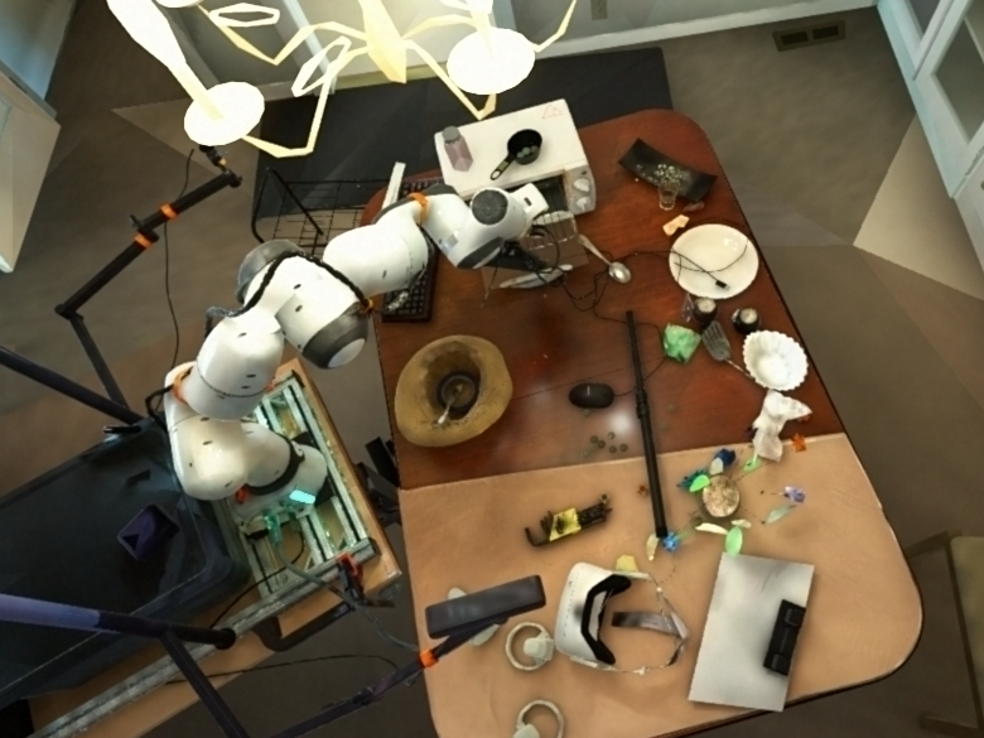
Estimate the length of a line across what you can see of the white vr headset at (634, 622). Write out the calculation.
Physical span ~ 26.8 cm
Edges: (557, 610), (688, 631)
Apparent span = sqrt((688 - 557)**2 + (631 - 610)**2) = 133 px
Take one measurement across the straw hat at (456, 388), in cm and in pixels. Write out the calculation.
Physical span ~ 27.6 cm
Edges: (395, 409), (508, 371)
Apparent span = sqrt((508 - 395)**2 + (409 - 371)**2) = 119 px
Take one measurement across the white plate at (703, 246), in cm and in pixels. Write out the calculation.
Physical span ~ 21.9 cm
Edges: (669, 261), (757, 261)
Apparent span = 757 - 669 = 88 px
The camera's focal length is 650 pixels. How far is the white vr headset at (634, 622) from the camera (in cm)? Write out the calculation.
Distance from the camera = focal length * physical span / apparent span = 650 * 26.8 / 133 = 131.0 cm
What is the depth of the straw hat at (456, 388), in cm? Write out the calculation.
Distance from the camera = focal length * physical span / apparent span = 650 * 27.6 / 119 = 150.8 cm
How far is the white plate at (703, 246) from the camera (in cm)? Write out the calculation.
Distance from the camera = focal length * physical span / apparent span = 650 * 21.9 / 88 = 161.8 cm
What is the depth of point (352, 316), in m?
0.986
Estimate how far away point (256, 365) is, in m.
0.959
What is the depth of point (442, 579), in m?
1.438
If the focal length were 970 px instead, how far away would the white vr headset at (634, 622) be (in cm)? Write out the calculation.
Distance from the camera = focal length * physical span / apparent span = 970 * 26.8 / 133 = 195.5 cm
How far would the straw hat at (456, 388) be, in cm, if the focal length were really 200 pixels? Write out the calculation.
Distance from the camera = focal length * physical span / apparent span = 200 * 27.6 / 119 = 46.4 cm
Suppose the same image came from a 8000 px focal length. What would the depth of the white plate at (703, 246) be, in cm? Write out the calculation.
Distance from the camera = focal length * physical span / apparent span = 8000 * 21.9 / 88 = 1990.9 cm
